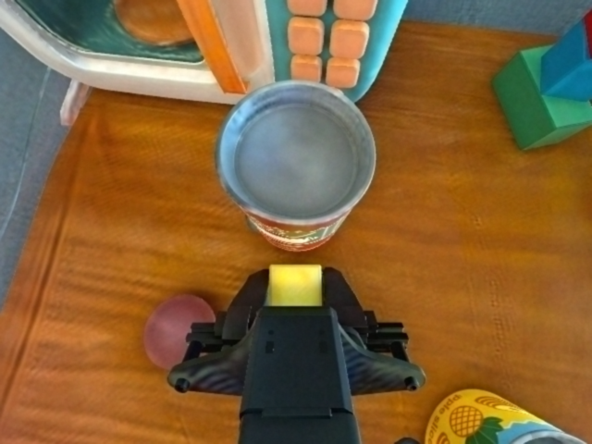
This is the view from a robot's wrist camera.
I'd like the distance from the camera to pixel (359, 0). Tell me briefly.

Roughly 11.6 cm from the viewpoint.

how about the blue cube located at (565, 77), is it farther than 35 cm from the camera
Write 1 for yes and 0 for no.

0

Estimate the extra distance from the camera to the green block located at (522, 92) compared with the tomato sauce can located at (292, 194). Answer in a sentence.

The green block located at (522, 92) is 6.8 cm farther back.

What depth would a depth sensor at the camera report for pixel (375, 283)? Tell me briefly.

Somewhere near 18.4 cm.

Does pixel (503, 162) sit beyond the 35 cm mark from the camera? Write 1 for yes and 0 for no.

0

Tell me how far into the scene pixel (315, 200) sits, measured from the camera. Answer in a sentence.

Pixel (315, 200) sits about 12.2 cm away.

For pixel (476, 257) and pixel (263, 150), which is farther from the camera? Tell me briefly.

pixel (476, 257)

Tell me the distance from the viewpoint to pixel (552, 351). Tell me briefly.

17.4 cm from the camera.

